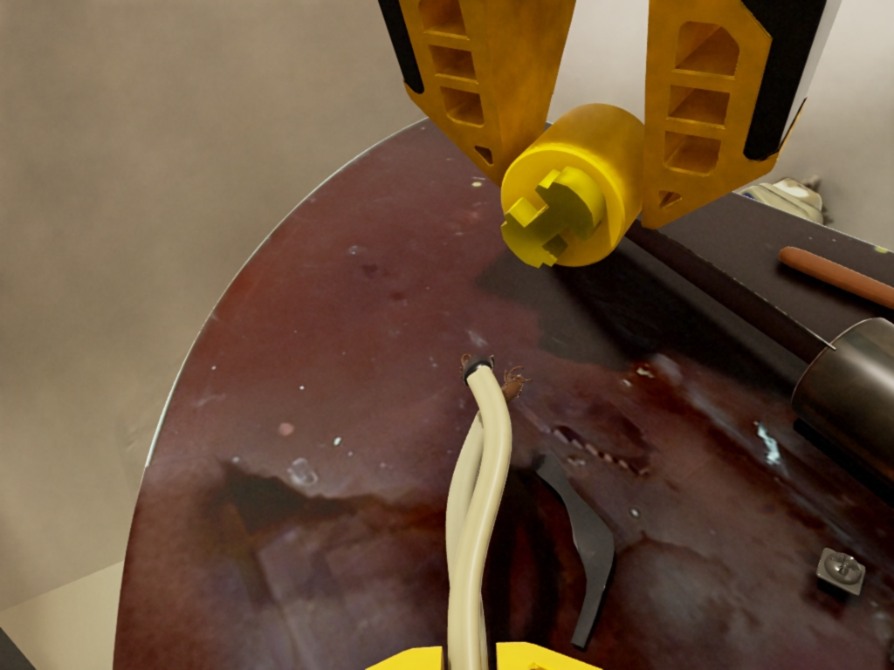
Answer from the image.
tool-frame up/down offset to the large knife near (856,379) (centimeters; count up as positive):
+1.7
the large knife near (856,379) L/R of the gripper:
right
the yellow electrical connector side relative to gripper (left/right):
right
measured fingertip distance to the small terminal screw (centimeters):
8.1
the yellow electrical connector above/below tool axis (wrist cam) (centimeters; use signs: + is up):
+5.3
